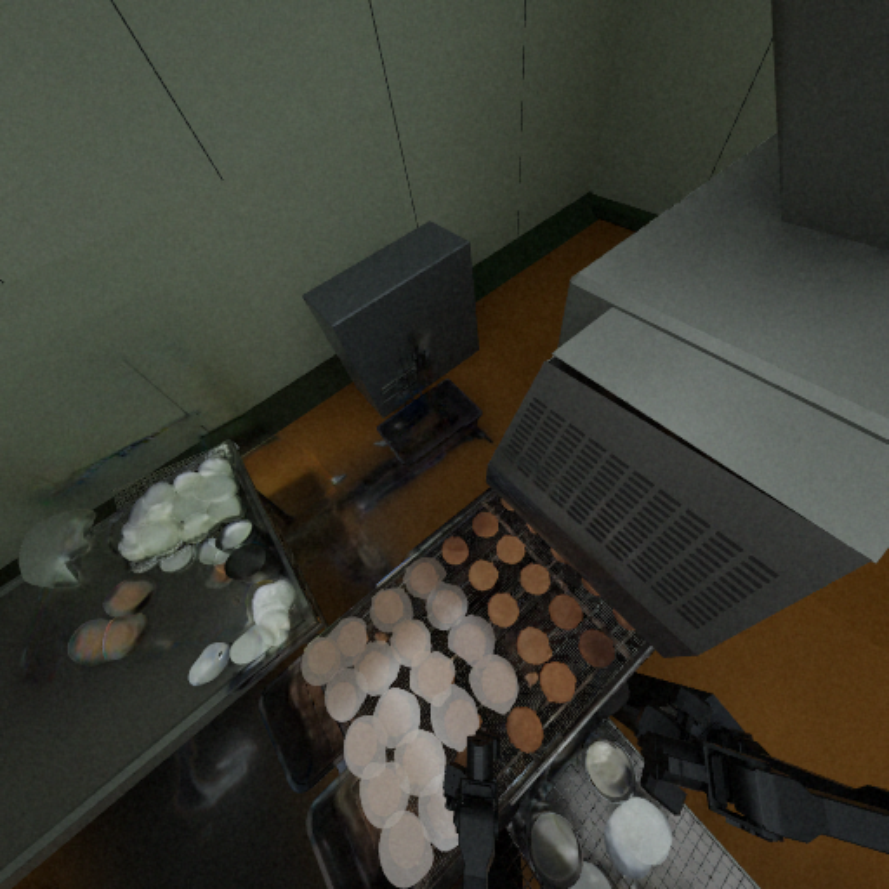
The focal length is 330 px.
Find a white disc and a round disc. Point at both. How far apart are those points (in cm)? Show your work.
White disc: pixel (271, 629), depth ≈ 120.3 cm
Round disc: pixel (393, 619), depth ≈ 101.6 cm
Gap in the image plane ≈ 49.4 cm
Depth gap = 120.3 − 101.6 = 18.7 cm
Distance = √(gap in the image plane² + depth gap²) = √(49.4² + 18.7²) = 52.8 cm
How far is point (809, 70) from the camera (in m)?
0.626
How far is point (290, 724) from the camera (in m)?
1.130
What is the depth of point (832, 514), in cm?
55.0
